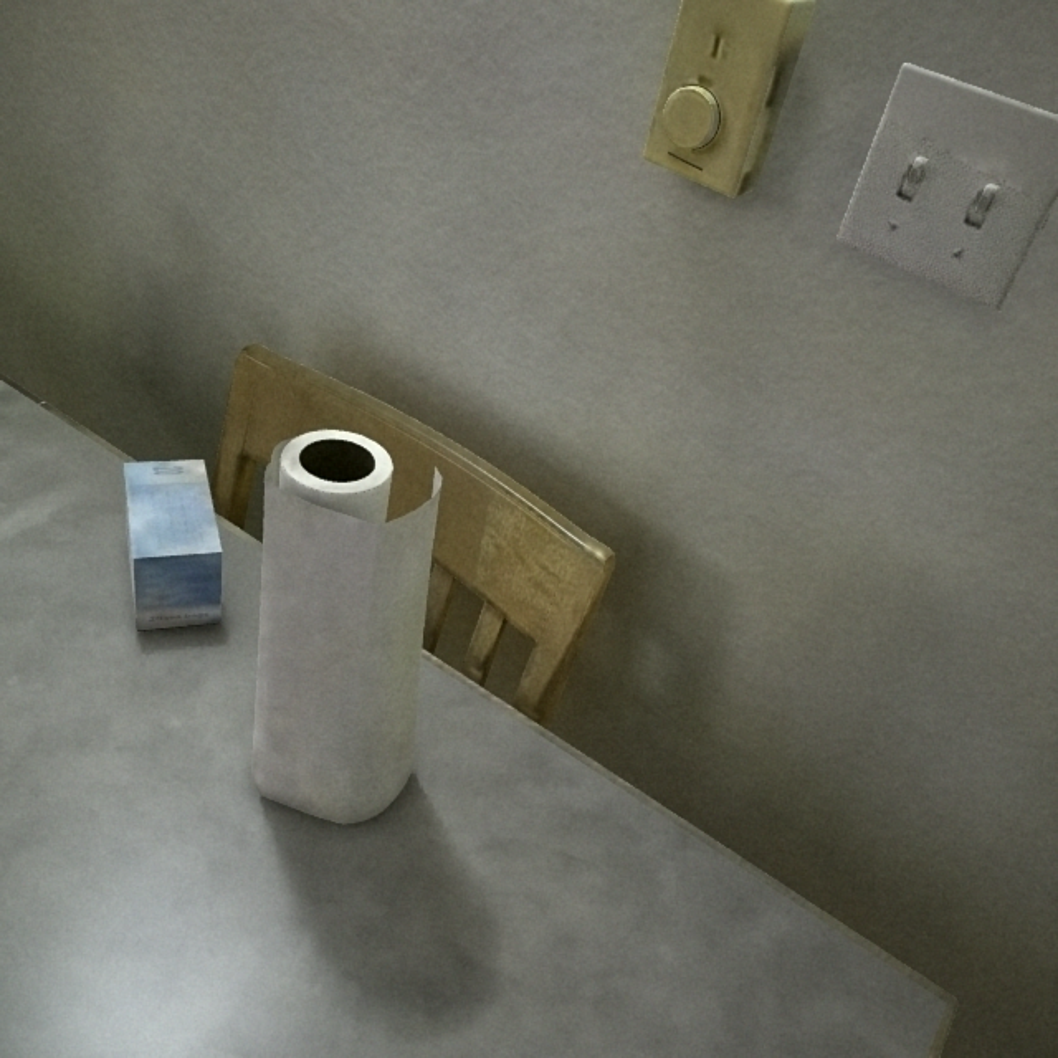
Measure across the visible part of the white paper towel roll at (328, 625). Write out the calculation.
Physical size: about 10.4 cm
Edges: (259, 618), (422, 635)
Size in the image = sqrt((422 - 259)^2 + (635 - 618)^2) = 164 px
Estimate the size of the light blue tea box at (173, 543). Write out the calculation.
Physical size: about 14.7 cm
Edges: (166, 461), (182, 626)
Size in the image = sqrt((182 - 166)^2 + (626 - 461)^2) = 166 px
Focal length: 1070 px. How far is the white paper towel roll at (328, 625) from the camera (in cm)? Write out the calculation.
Distance = focal length * physical size / size in the image = 1070 * 10.4 / 164 = 67.9 cm
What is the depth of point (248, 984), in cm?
66.0
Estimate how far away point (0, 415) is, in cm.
106.4
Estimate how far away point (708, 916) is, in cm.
76.0
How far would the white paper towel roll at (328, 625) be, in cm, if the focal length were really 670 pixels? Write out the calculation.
Distance = focal length * physical size / size in the image = 670 * 10.4 / 164 = 42.5 cm
